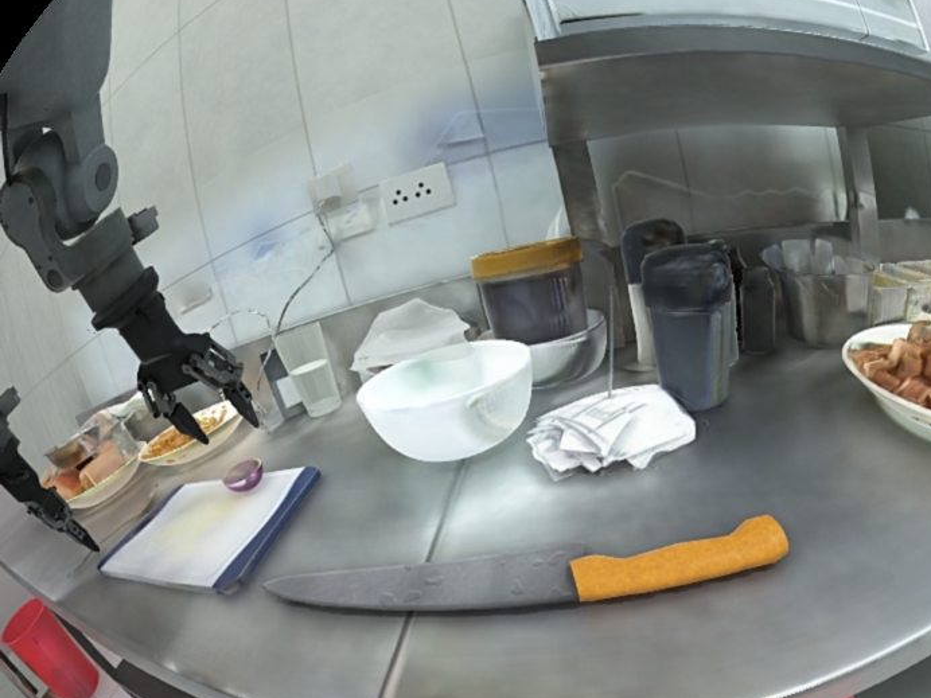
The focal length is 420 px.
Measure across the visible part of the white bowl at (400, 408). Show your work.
Actual size ≈ 15.6 cm
Opposite edges: (372, 427), (531, 381)
Size in the image = sqrt((531 - 372)^2 + (427 - 381)^2) = 166 px
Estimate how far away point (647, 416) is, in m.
0.356
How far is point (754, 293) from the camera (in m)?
0.450
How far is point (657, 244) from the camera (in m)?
0.440
